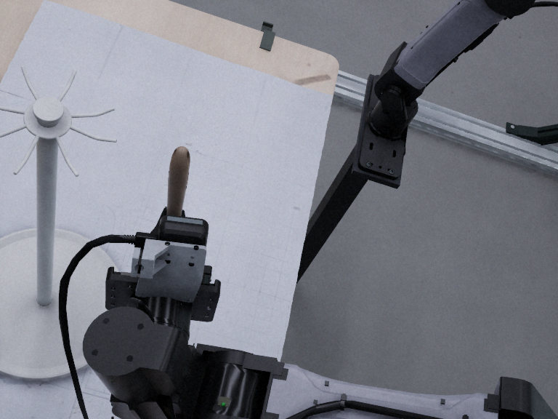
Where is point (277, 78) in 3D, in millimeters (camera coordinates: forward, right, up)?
(1274, -2, 221)

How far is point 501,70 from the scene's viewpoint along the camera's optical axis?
237.9 cm

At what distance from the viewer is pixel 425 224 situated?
2.017 m

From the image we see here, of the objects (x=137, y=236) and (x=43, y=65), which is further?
(x=43, y=65)

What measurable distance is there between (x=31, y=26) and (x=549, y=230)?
4.965ft

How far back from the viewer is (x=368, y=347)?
180.2 centimetres

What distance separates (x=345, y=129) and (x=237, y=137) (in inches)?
37.28

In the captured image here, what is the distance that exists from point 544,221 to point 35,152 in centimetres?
151.6

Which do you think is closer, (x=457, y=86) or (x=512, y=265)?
(x=512, y=265)

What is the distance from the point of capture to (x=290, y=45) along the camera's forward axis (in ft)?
4.398

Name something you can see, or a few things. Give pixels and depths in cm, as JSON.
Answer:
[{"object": "white utensil stand", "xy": [38, 282], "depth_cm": 91.5}]

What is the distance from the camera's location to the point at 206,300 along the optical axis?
0.693 metres

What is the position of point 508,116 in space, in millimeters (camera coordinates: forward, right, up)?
(2291, 693, 282)

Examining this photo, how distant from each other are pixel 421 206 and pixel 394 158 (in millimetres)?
836

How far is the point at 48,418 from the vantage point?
3.022 feet

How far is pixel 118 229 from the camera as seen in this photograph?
3.493ft

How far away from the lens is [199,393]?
635 mm

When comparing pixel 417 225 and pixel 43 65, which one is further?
pixel 417 225
